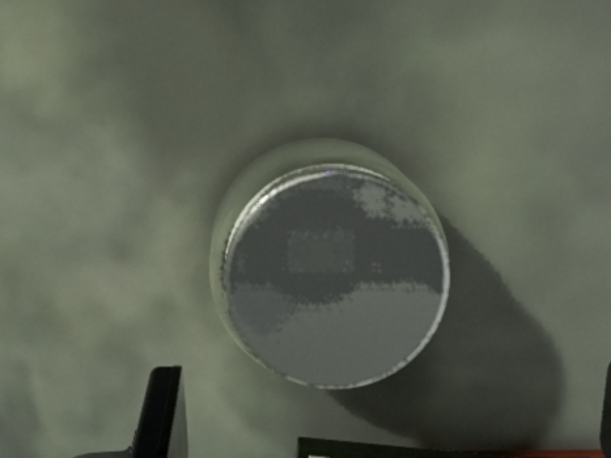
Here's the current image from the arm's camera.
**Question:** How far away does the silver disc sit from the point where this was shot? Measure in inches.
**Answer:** 8.4 inches

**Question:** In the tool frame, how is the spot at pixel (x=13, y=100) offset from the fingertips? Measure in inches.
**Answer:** left: 4.3 inches; up: 1.9 inches; forward: 4.3 inches

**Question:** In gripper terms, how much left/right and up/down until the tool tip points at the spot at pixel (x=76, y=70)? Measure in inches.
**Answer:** left: 3.4 inches; up: 2.3 inches

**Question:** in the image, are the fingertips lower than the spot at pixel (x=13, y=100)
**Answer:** yes

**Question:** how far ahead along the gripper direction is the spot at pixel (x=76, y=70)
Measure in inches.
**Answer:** 4.3 inches

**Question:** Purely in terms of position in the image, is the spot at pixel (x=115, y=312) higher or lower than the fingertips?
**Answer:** higher

